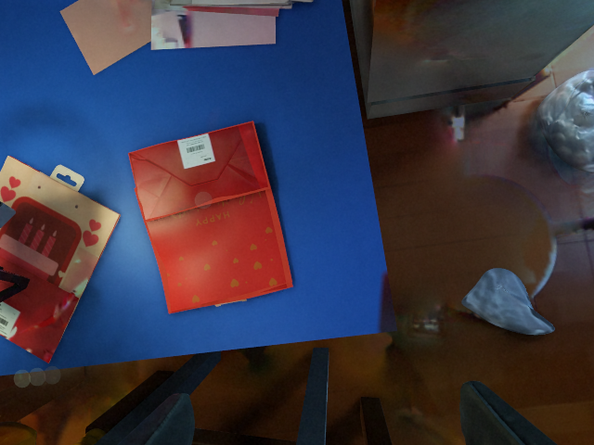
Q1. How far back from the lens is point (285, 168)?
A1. ~44.6 centimetres

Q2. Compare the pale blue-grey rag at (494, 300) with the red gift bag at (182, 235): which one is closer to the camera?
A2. the red gift bag

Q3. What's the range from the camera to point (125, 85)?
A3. ~47.7 centimetres

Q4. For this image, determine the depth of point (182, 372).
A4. ~73.2 centimetres

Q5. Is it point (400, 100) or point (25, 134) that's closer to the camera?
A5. point (25, 134)

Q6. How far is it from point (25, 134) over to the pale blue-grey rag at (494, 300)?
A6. ~103.3 centimetres

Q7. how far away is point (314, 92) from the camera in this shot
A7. ~44.4 centimetres

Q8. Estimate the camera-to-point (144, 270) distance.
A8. ~46.6 centimetres

